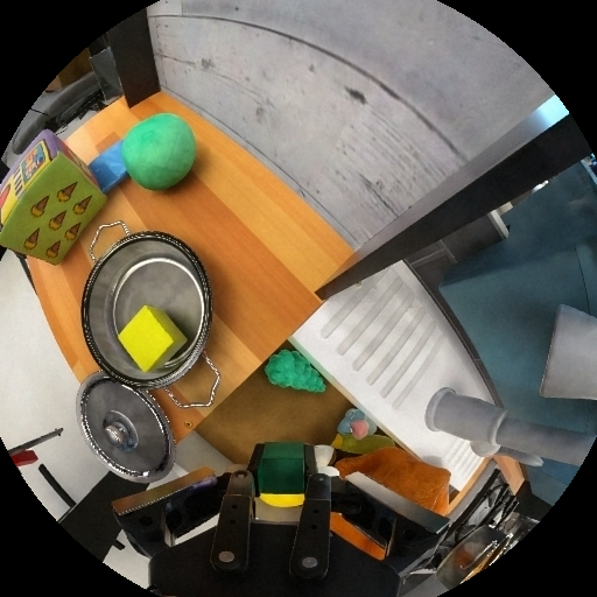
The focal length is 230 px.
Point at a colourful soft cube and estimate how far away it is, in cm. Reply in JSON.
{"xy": [62, 217], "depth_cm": 10.0}
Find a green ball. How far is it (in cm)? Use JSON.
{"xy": [169, 140], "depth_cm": 11.0}
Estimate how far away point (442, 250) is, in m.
0.141
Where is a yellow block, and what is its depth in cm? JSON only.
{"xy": [162, 341], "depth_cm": 11.1}
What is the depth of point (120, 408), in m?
0.120
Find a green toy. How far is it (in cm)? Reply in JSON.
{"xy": [288, 365], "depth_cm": 21.8}
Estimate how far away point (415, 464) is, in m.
0.153
